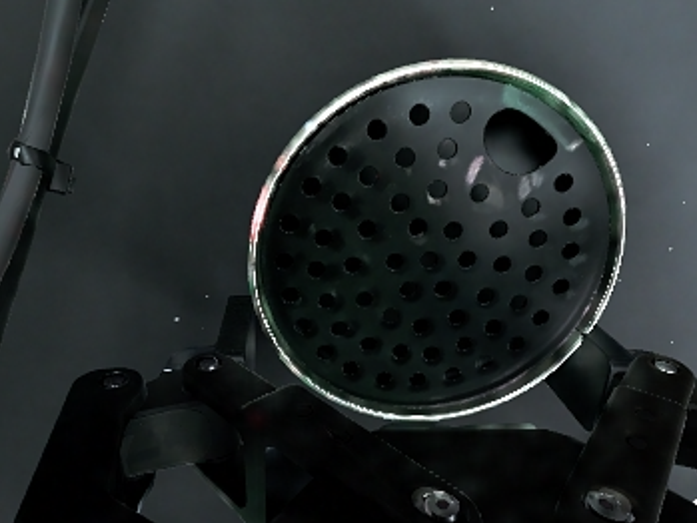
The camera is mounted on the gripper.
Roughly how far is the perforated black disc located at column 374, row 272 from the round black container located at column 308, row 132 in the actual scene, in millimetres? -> I'd say 37 mm.
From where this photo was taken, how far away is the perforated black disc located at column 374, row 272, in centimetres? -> Somewhere near 13.1 cm.
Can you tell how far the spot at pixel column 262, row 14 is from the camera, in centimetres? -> Maybe 14.1 cm.
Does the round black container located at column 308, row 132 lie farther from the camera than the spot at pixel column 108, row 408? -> Yes
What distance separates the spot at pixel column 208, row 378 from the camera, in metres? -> Roughly 0.104 m from the viewpoint.
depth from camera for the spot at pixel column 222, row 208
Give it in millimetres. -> That's 156 mm.
